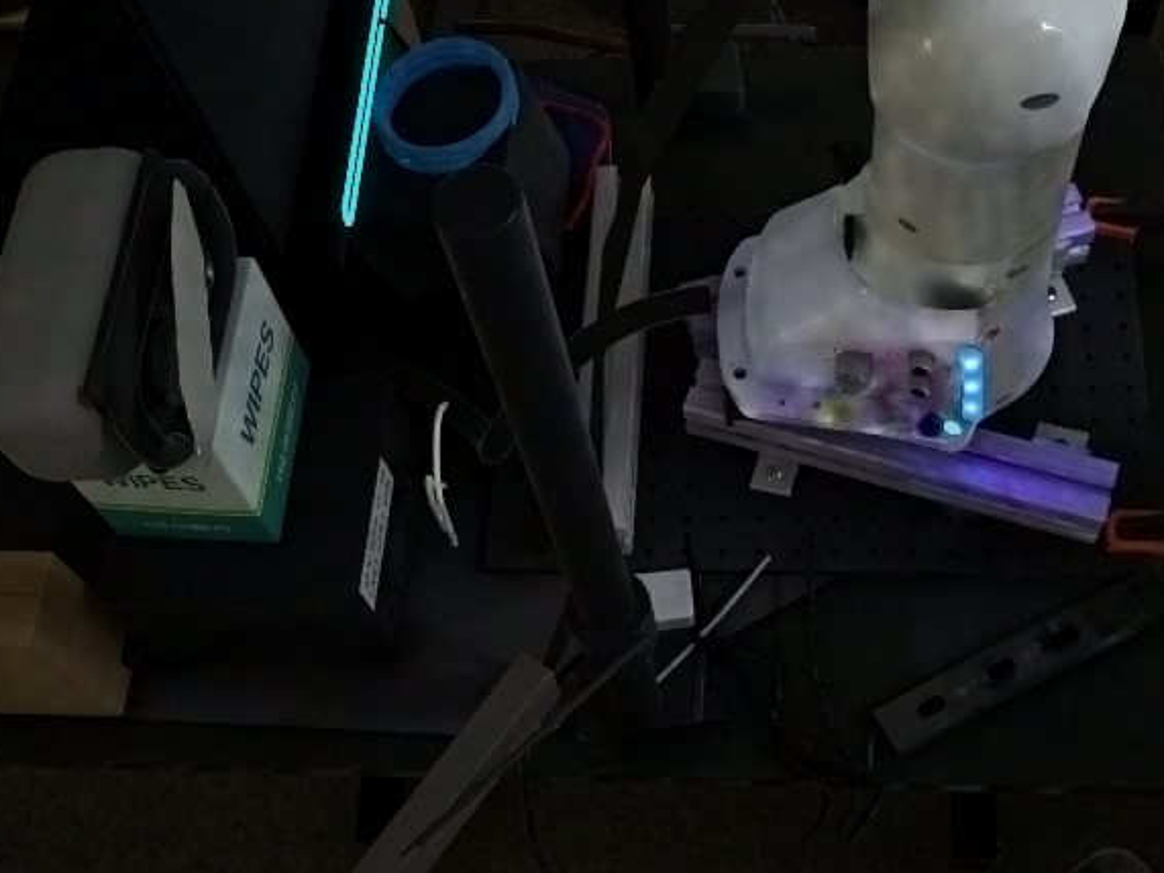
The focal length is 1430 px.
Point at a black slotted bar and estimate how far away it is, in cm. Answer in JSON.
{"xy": [1107, 623], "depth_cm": 91.2}
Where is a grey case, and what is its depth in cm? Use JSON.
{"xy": [58, 319], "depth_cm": 73.4}
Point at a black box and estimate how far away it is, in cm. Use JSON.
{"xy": [323, 584], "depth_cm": 88.7}
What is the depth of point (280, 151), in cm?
94.5
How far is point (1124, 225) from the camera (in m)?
1.03
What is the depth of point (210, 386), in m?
0.72
